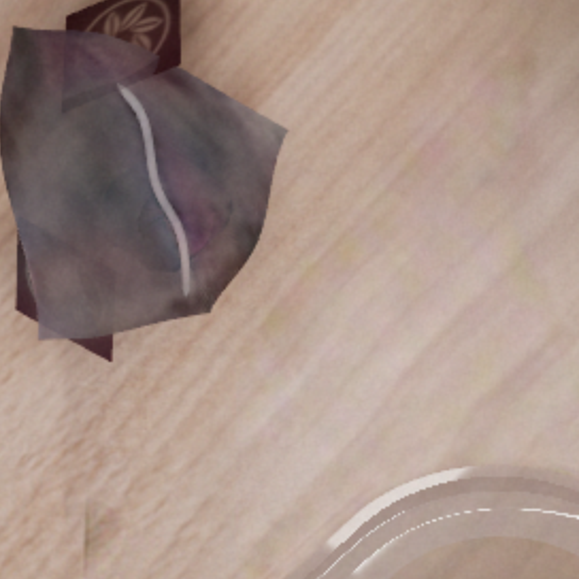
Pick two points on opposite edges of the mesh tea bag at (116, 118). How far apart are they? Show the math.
Real size: about 5.1 cm
Edges: (79, 11), (185, 316)
Size in the image = sqrt((185 - 79)^2 + (316 - 11)^2) = 323 px
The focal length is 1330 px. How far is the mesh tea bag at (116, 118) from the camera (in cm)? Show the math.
Distance from the camera = focal length * real size / size in the image = 1330 * 5.1 / 323 = 21.0 cm
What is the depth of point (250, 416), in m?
0.260
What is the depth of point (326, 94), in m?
0.226
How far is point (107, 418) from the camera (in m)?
0.261
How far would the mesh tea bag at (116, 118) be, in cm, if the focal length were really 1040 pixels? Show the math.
Distance from the camera = focal length * real size / size in the image = 1040 * 5.1 / 323 = 16.4 cm
